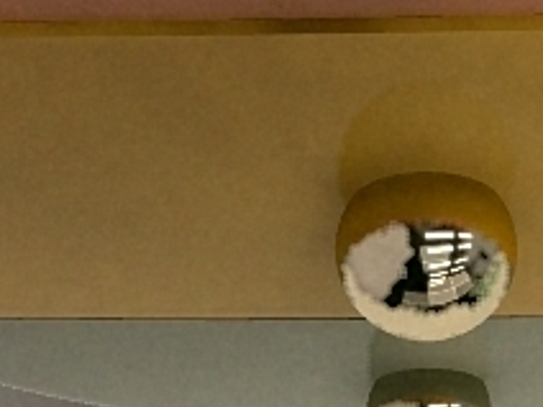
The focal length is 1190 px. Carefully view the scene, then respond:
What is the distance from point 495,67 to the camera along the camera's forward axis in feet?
0.415

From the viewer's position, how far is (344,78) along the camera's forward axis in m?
0.130

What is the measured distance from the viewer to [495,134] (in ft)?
0.455

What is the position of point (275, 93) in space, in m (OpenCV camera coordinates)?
(0.001, -0.012, 0.134)

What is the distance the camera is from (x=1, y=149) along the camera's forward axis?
15.0 cm

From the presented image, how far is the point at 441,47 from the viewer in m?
0.124

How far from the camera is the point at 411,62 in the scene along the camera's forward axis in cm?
12.7

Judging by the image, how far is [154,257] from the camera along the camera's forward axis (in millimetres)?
176

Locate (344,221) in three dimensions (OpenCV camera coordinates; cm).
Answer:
(0.9, 0.2, 15.1)

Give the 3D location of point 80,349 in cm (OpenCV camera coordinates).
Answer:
(-3.3, 2.6, 21.6)

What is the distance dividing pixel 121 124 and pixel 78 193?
2.0cm

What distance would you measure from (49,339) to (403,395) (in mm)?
63

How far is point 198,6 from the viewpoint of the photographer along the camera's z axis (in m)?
0.123

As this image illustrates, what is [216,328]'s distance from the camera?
20.2 cm
